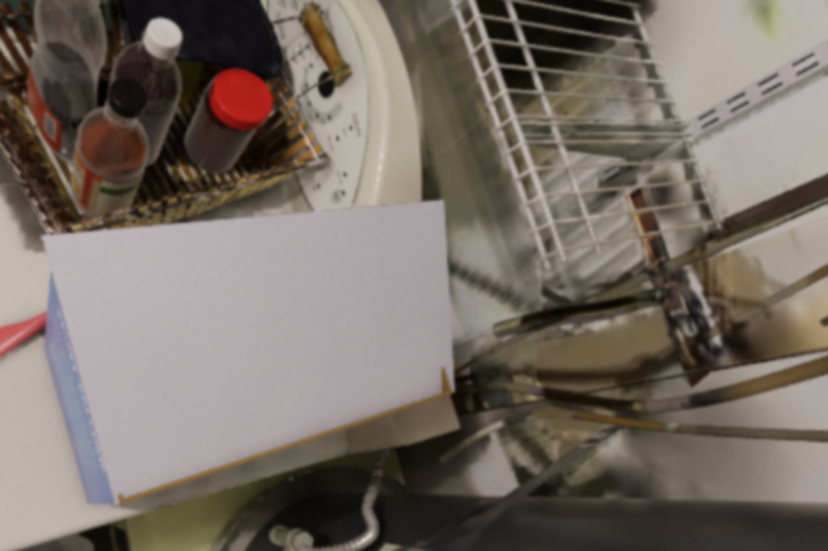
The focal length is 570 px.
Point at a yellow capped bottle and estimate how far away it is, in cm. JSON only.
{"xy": [82, 53], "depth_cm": 48.0}
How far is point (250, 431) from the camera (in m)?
0.400
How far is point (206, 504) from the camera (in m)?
1.090
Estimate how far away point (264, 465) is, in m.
0.639
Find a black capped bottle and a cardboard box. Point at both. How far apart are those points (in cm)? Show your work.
Black capped bottle: pixel (109, 136), depth ≈ 49.0 cm
Cardboard box: pixel (184, 364), depth ≈ 36.3 cm
Difference across the image ≈ 21.5 cm
Depth difference = 49.0 − 36.3 = 12.7 cm
Distance = √(difference across the image² + depth difference²) = √(21.5² + 12.7²) = 25.0 cm
